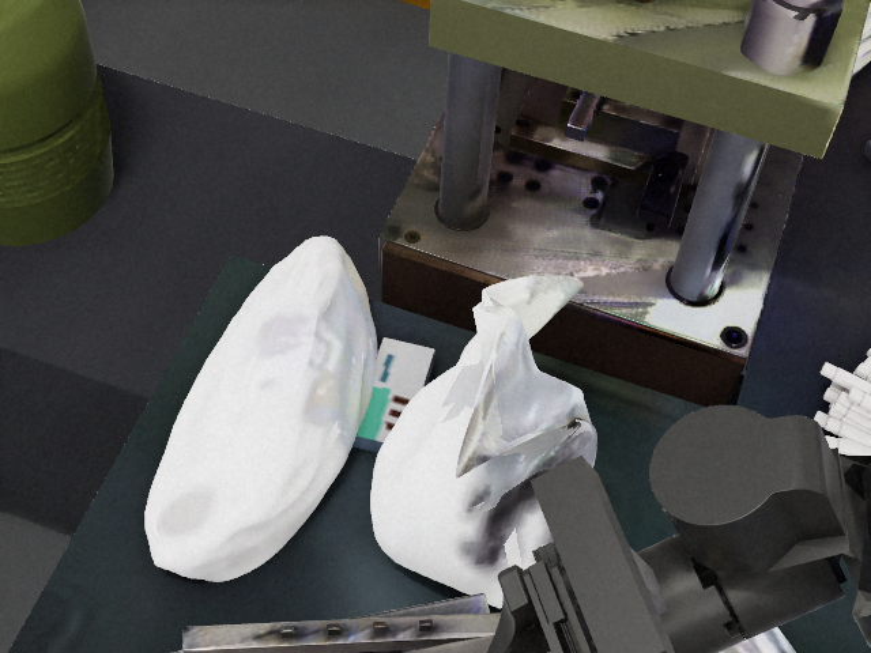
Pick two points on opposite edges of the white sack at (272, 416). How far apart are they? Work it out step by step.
True size ≈ 13.4 cm
Edges: (197, 377), (348, 456)
Apparent size = √((348 − 197)² + (456 − 377)²) = 170 px
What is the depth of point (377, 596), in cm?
91.6
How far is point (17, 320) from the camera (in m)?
1.458
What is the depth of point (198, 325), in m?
1.051
